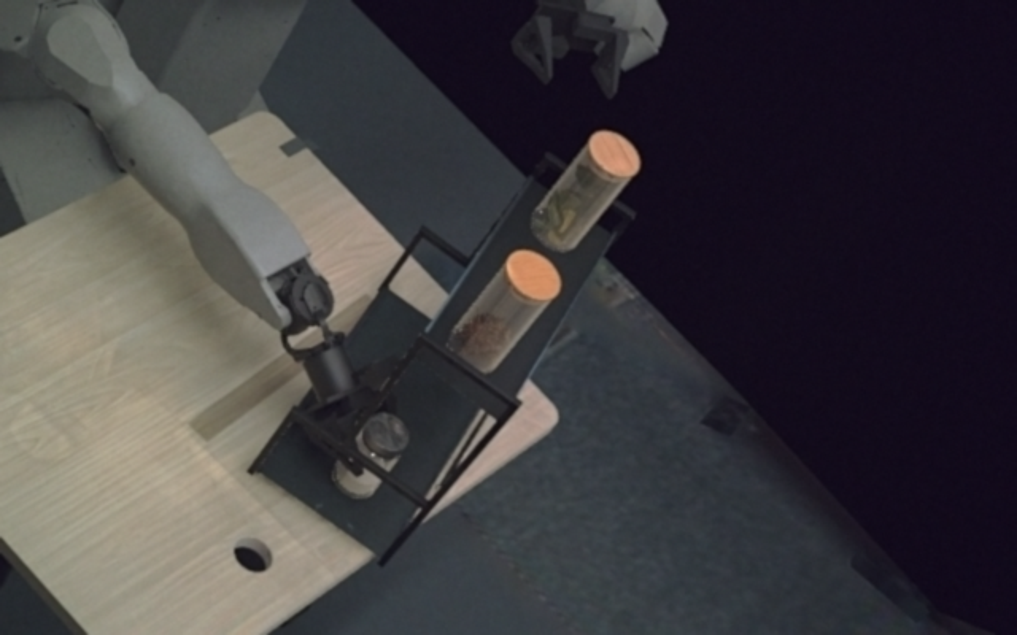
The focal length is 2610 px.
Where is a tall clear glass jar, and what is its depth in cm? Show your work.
Position in the image: (593, 191)
Endpoints: (554, 186), (596, 218)
Size in pixels = sqrt((596 - 554)^2 + (218 - 186)^2) = 53 px
Actual size: about 6.4 cm
Depth = focal length * actual size / size in pixels = 2610 * 6.4 / 53 = 315.2 cm
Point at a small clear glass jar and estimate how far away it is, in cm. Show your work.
Position in the image: (369, 481)
Endpoints: (332, 474), (376, 488)
Size in pixels = sqrt((376 - 332)^2 + (488 - 474)^2) = 46 px
Actual size: about 5.8 cm
Depth = focal length * actual size / size in pixels = 2610 * 5.8 / 46 = 329.1 cm
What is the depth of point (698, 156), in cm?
447.5
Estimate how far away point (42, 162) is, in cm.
389.2
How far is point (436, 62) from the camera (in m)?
4.75
